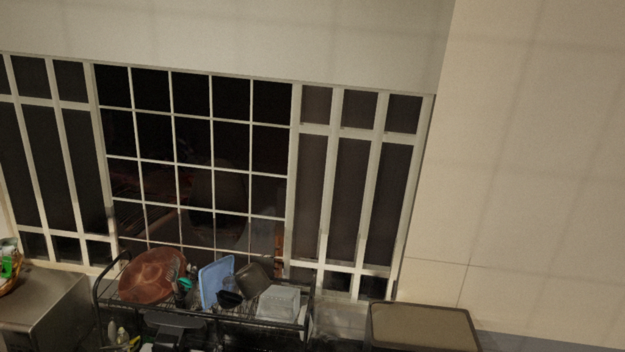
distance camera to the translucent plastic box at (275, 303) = 5.3 ft
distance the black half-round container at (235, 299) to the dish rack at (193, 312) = 0.6 ft
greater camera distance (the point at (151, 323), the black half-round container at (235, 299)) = the black half-round container at (235, 299)
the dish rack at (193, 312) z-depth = 5.3 ft
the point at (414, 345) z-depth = 5.3 ft
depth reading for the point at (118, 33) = 5.0 ft
